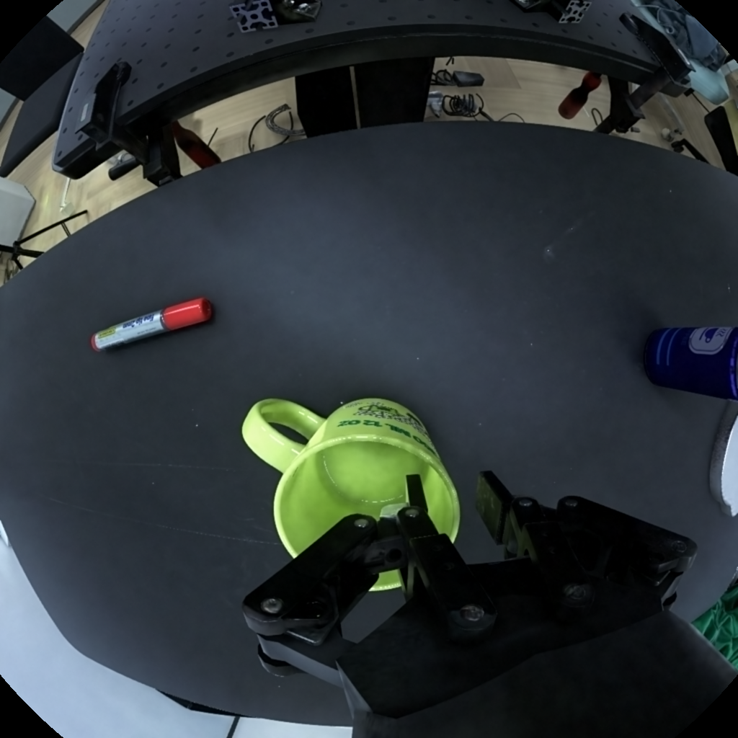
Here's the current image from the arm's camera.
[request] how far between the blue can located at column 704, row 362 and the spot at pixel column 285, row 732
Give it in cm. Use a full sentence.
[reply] The blue can located at column 704, row 362 and the spot at pixel column 285, row 732 sit about 129.0 centimetres from each other.
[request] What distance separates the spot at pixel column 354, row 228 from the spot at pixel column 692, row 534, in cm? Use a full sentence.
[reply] The vector from the spot at pixel column 354, row 228 to the spot at pixel column 692, row 534 has a length of 50.5 centimetres.
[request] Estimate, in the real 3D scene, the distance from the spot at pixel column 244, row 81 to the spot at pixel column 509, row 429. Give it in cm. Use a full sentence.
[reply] The spot at pixel column 509, row 429 lies at a distance from the spot at pixel column 244, row 81 of about 33.5 centimetres.
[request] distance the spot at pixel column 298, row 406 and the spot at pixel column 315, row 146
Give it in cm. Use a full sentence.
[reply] The segment joining the spot at pixel column 298, row 406 and the spot at pixel column 315, row 146 has a length of 19.8 centimetres.
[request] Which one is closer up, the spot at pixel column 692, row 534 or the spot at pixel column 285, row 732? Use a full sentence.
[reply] Looking at the spot at pixel column 692, row 534 and the spot at pixel column 285, row 732, what sits nearer the lens is the spot at pixel column 692, row 534.
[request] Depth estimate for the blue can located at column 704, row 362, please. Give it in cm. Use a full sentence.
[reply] The camera depth at the blue can located at column 704, row 362 is 14.4 centimetres.
